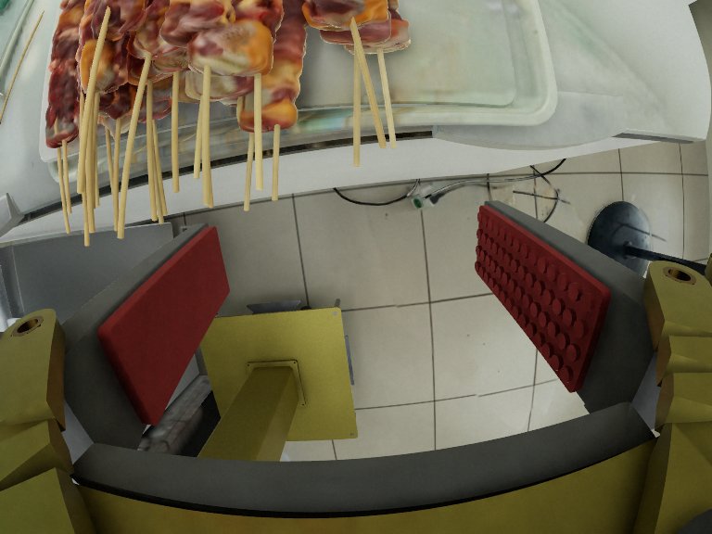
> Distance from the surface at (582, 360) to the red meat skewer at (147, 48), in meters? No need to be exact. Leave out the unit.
0.3
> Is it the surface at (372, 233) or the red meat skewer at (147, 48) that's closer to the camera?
red meat skewer at (147, 48)
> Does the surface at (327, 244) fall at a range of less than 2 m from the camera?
Yes.
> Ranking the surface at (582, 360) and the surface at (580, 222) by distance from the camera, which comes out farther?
surface at (580, 222)
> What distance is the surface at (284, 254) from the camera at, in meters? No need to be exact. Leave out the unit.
1.3
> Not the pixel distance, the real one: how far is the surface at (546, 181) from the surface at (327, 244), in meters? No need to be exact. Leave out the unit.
0.9
